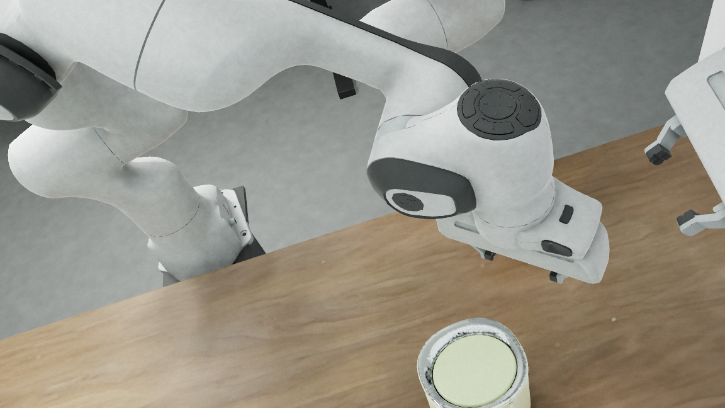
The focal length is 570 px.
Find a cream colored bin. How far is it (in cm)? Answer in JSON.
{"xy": [467, 356], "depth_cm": 64.7}
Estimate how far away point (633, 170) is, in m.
0.94
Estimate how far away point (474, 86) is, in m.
0.51
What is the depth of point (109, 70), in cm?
47.4
